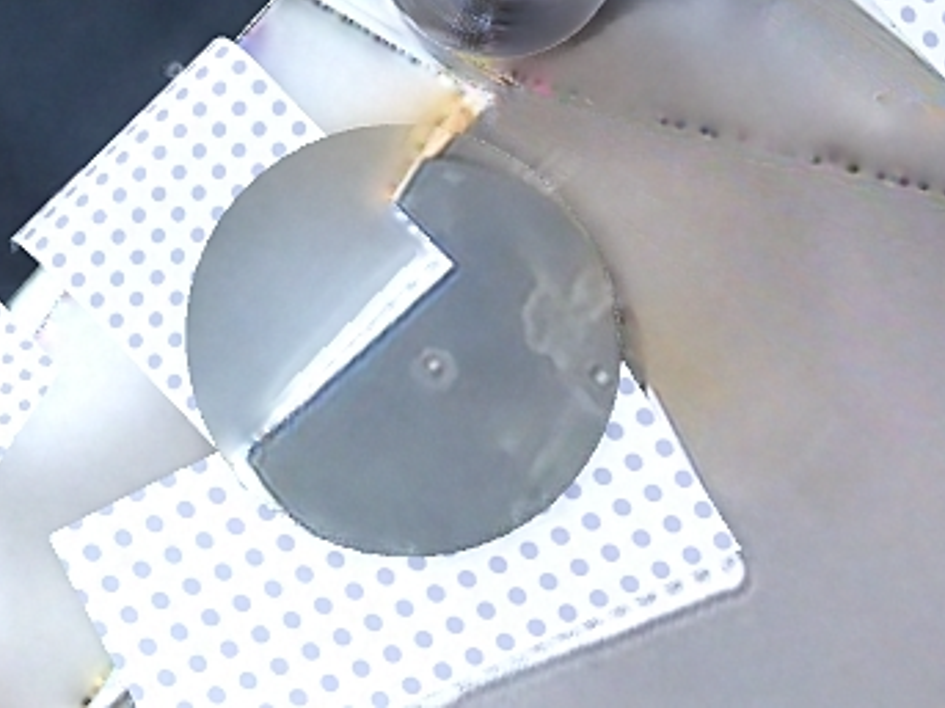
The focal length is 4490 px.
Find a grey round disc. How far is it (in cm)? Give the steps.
Pixel: (422, 359)
Edges: (248, 186), (558, 496)
Apparent size = sqrt((558 - 248)^2 + (496 - 186)^2) = 438 px
Real size ≈ 19.3 cm
Depth = focal length * real size / apparent size = 4490 * 19.3 / 438 = 197.8 cm
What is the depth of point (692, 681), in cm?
196.3
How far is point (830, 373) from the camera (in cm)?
199.3
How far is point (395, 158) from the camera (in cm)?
201.4
